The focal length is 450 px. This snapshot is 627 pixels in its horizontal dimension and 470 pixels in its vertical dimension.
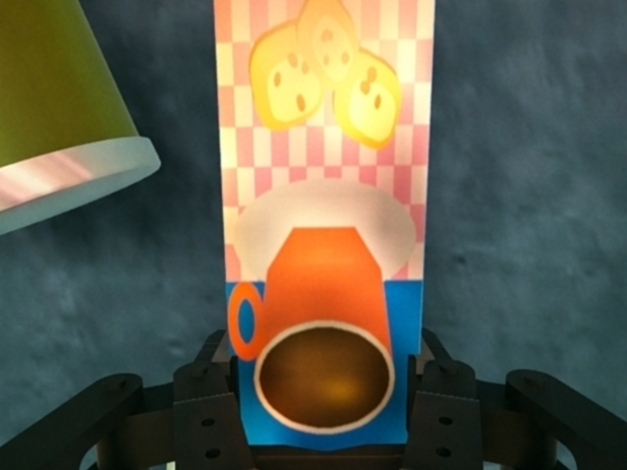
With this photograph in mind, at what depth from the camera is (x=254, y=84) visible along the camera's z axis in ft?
0.36

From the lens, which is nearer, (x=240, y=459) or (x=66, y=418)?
(x=240, y=459)

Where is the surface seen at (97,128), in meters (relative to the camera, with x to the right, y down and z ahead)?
(-0.053, -0.026, 0.110)

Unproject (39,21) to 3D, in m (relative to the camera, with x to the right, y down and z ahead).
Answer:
(-0.063, -0.049, 0.103)

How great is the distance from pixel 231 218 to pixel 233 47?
0.135 ft

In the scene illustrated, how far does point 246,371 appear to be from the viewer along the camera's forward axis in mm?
123

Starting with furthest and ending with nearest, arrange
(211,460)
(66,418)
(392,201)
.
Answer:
(392,201) > (66,418) > (211,460)

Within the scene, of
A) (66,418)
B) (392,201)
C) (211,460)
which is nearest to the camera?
(211,460)

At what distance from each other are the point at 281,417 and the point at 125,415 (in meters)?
0.04

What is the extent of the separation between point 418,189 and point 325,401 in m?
0.06

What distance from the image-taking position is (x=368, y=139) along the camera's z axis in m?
0.11

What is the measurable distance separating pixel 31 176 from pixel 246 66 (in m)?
0.05

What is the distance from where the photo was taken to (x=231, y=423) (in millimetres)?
82

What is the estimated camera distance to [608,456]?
80mm

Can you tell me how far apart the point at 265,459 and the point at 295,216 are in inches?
2.22

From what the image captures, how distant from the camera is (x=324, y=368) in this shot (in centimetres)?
12.3

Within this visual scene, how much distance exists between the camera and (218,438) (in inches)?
3.05

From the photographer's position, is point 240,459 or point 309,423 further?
point 309,423

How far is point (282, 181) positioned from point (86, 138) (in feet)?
0.16

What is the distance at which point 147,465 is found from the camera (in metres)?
0.10

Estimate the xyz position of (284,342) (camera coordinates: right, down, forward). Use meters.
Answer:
(-0.008, 0.029, 0.121)

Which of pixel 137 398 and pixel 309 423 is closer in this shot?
pixel 137 398

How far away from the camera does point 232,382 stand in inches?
4.72
